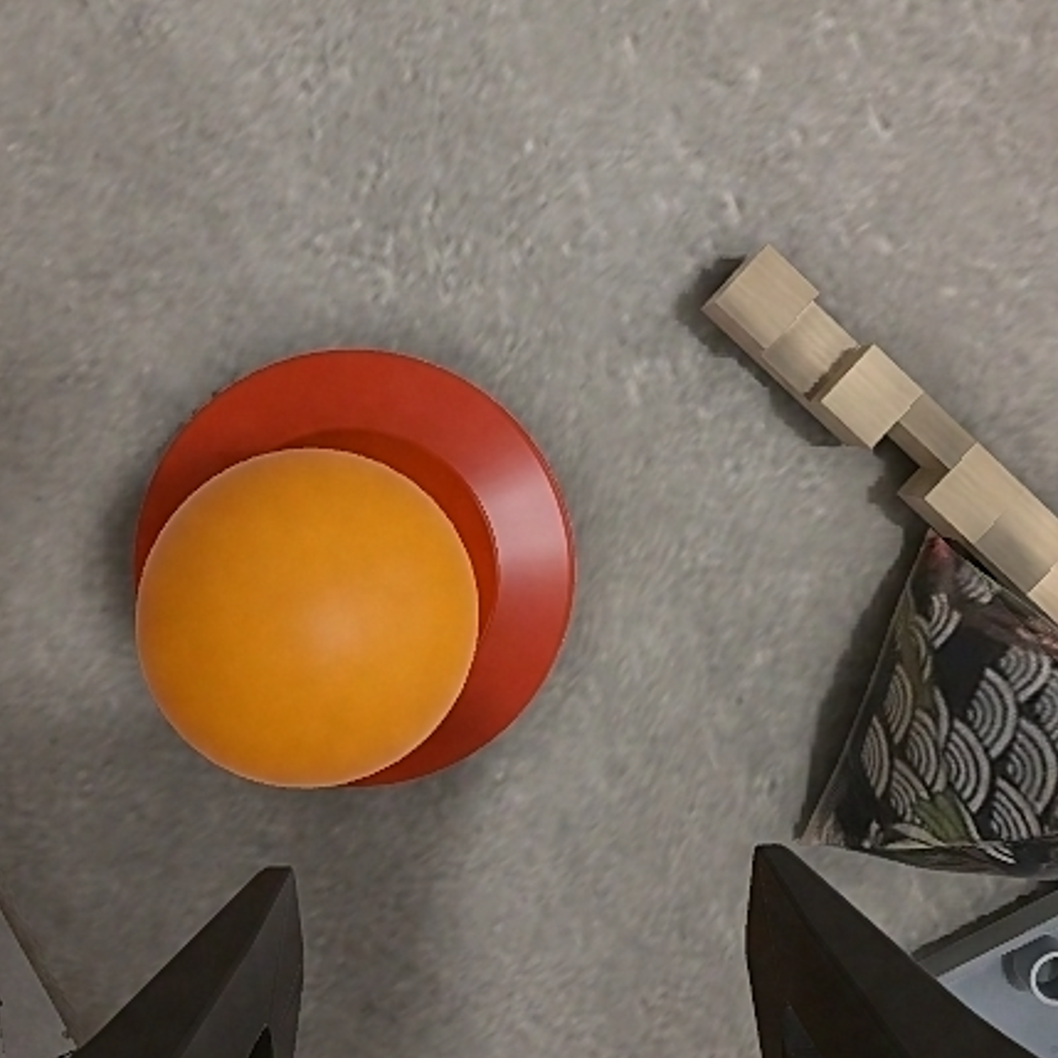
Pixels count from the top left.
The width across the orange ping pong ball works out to four centimetres.
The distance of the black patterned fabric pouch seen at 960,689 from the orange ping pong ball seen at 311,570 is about ten centimetres.
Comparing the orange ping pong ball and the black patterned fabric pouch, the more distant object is the black patterned fabric pouch.
